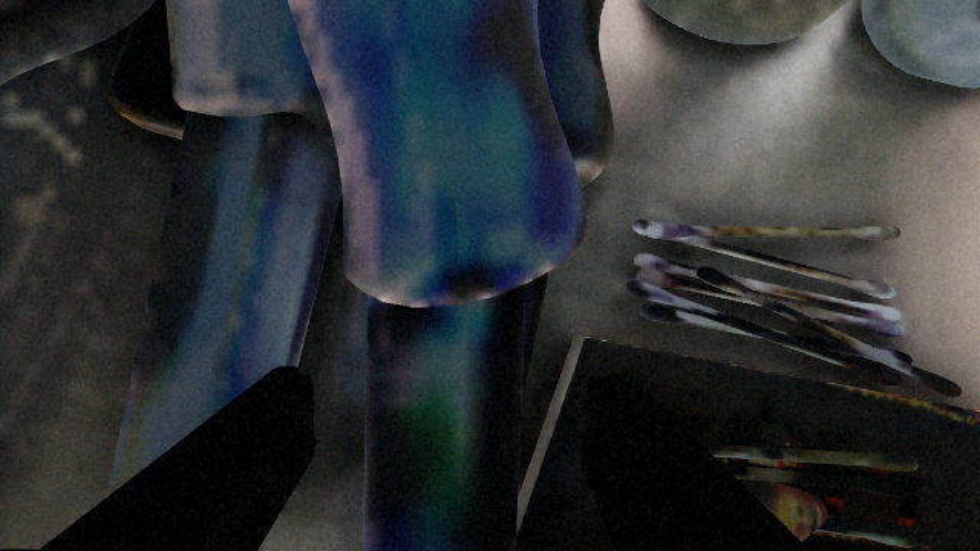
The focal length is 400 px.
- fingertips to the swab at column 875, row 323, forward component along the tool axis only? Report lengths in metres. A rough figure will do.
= 0.04
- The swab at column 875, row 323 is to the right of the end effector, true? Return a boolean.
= true
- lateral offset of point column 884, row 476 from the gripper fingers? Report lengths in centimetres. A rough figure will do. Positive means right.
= 10
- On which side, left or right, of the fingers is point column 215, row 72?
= left
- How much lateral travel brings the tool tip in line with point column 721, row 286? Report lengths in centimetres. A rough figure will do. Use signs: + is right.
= 7
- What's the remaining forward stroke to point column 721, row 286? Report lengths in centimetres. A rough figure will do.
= 4
